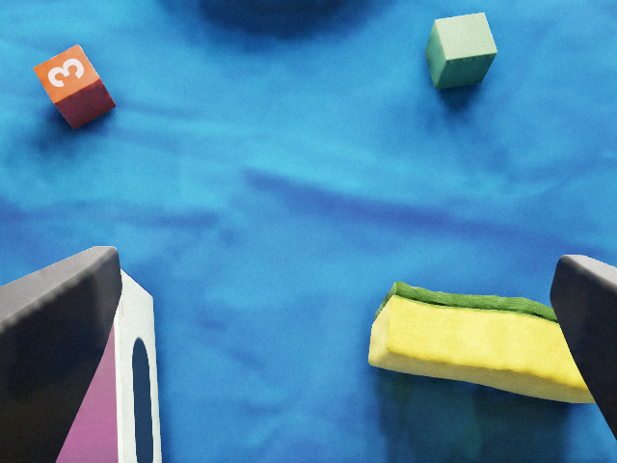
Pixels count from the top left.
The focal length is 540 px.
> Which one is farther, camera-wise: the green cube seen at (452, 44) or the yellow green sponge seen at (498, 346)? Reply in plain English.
The green cube is more distant.
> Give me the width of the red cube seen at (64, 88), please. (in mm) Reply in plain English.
That'd be about 29 mm.
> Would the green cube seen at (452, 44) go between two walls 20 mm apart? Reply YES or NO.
NO
